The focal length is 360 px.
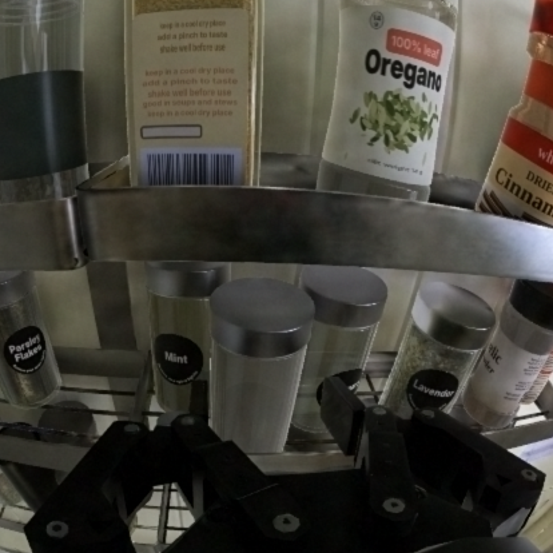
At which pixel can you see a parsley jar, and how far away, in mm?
[19,370], 163 mm

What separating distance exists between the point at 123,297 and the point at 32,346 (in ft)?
0.208

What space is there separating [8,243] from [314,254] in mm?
103

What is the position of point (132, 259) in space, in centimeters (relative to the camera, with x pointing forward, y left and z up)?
(11.0, 4.6, 0.6)

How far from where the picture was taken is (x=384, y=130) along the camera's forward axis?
4.30 inches

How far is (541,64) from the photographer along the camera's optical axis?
0.338ft

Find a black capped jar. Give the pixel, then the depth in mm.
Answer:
(508,349), 192 mm

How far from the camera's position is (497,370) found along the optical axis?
199mm

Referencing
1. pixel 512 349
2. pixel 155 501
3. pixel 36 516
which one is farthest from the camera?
pixel 155 501

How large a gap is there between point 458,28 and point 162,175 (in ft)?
0.630

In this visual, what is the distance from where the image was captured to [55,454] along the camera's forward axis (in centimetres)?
14.7

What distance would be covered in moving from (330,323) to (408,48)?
11.6cm

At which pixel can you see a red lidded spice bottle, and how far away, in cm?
(552, 142), 10.9 cm

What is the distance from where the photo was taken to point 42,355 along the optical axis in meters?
0.175

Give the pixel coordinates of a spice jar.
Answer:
(270, 309)

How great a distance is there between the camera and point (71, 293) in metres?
0.202

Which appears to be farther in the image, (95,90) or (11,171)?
(95,90)

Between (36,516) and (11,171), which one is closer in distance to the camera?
(36,516)

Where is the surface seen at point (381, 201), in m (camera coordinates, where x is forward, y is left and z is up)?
(0.112, -0.034, 0.024)

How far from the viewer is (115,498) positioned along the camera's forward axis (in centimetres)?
7.7

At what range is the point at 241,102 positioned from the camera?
0.338ft
